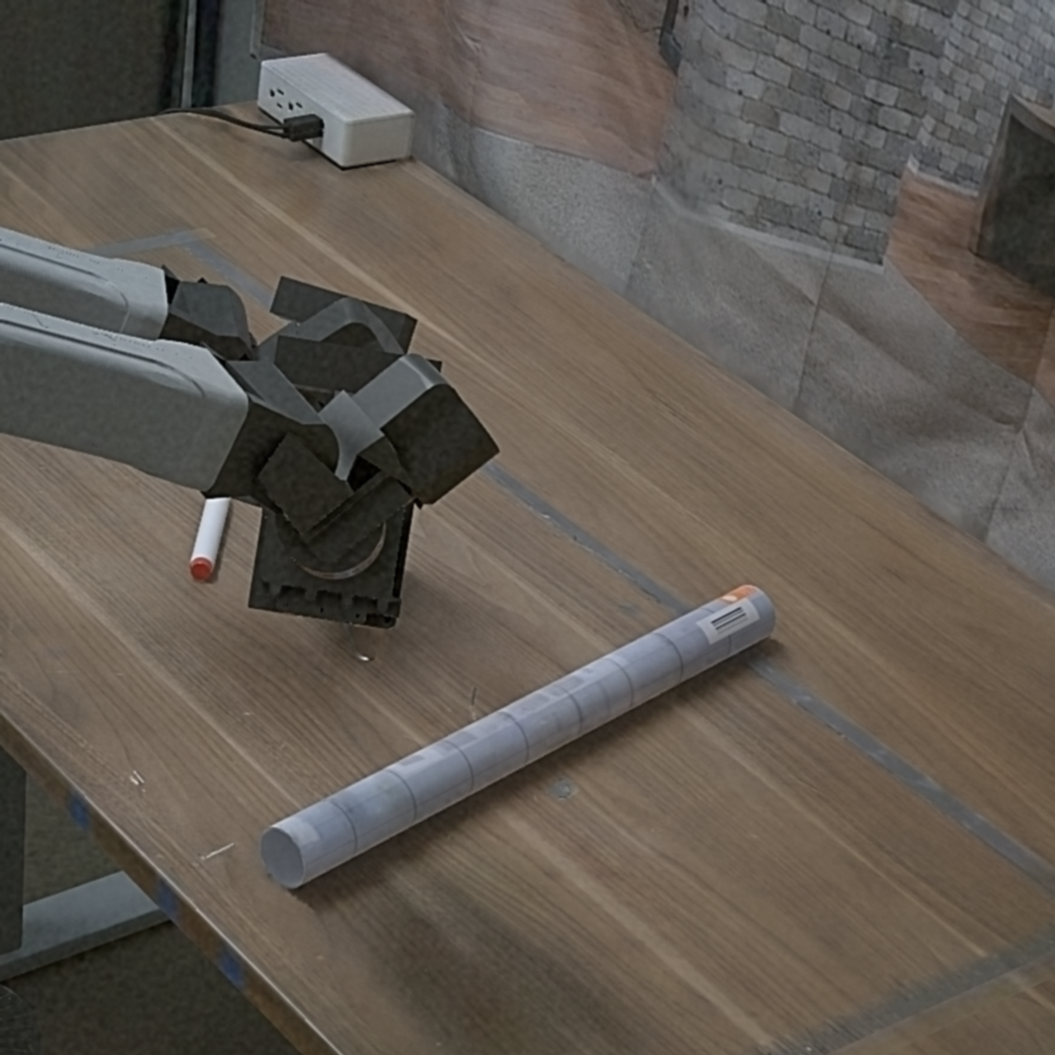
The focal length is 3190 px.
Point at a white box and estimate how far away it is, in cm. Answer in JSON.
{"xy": [379, 136], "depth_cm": 273.9}
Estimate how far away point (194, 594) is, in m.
2.130
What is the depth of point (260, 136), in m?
2.774
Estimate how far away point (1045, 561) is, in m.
2.316
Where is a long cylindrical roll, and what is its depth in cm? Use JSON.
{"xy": [599, 682], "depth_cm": 204.1}
